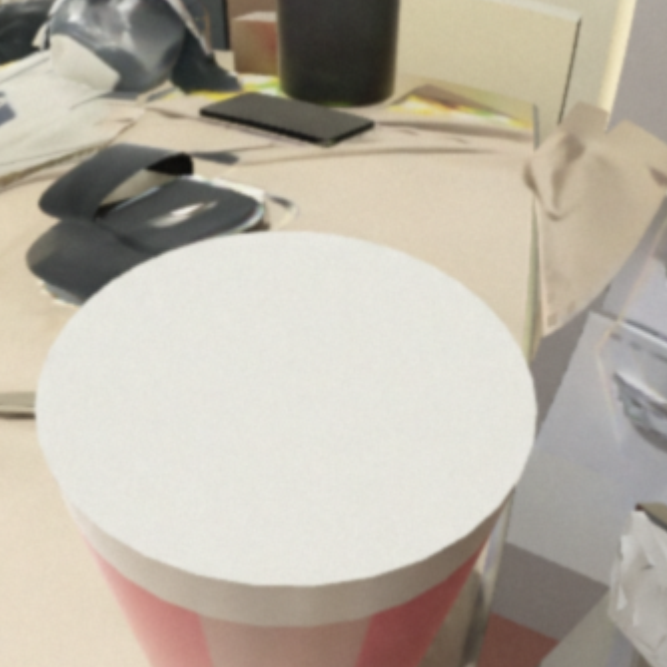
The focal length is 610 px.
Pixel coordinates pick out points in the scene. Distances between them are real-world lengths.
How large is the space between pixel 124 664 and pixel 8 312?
261 mm

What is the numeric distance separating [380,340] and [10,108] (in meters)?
0.696

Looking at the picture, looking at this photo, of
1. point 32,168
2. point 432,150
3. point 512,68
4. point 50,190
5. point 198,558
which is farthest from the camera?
point 512,68

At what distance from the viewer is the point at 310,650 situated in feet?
0.259

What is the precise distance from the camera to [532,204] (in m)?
0.524

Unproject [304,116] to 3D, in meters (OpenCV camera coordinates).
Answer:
(-0.024, -0.233, 0.628)

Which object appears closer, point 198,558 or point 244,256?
point 198,558

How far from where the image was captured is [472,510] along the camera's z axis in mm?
76

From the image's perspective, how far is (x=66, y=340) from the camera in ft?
0.320

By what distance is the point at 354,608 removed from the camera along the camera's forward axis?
2.84 inches

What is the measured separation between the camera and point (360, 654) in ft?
0.279

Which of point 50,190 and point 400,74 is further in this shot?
point 400,74

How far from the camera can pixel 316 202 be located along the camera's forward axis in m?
0.488

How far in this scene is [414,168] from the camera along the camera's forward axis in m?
0.557

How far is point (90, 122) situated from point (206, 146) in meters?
0.165

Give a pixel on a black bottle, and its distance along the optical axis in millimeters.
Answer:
[326, 36], 623 millimeters

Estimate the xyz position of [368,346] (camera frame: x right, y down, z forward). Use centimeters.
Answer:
(0.6, 0.2, 9.9)

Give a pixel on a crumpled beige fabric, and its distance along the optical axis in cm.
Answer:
(66, 130), 60.8 cm

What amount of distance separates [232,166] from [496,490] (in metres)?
0.506
